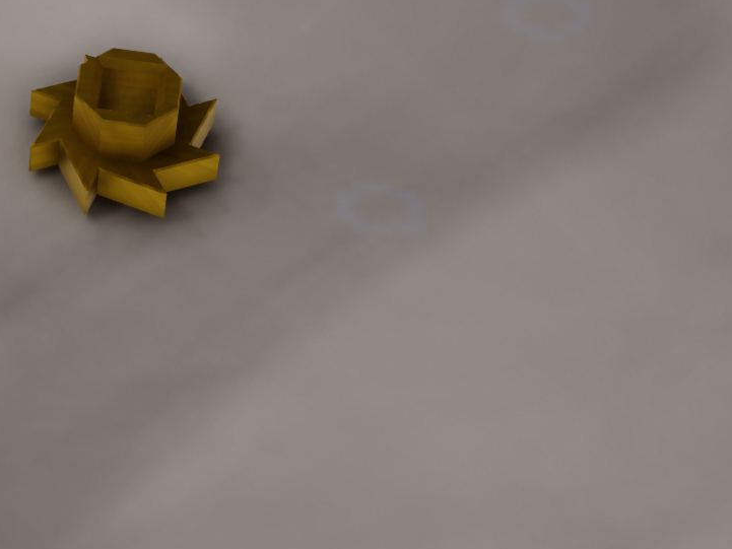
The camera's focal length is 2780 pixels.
What distance separates the ratchet seen at (138, 136) from the camera? Answer: ~42.2cm
What distance separates the point at (248, 26) from the camera? Answer: ~45.9cm
What distance separates the point at (723, 544) from the camera? Answer: ~40.3cm
